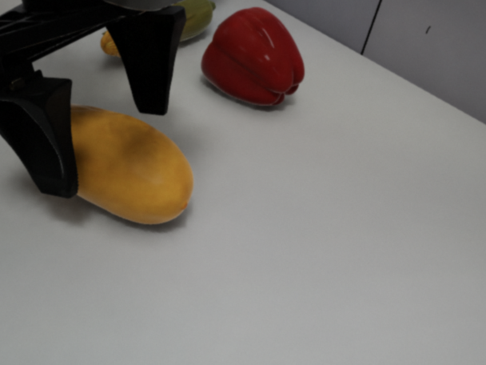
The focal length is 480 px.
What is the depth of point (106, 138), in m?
0.28
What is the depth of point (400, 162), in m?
0.42
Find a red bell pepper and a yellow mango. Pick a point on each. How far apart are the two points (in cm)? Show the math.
Red bell pepper: pixel (252, 51), depth ≈ 42.2 cm
Yellow mango: pixel (120, 176), depth ≈ 27.3 cm
Difference in the image plane ≈ 13.7 cm
Depth difference = 42.2 - 27.3 = 14.9 cm
Distance = √(difference in the image plane² + depth difference²) = √(13.7² + 14.9²) = 20.2 cm
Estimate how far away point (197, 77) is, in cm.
49.0
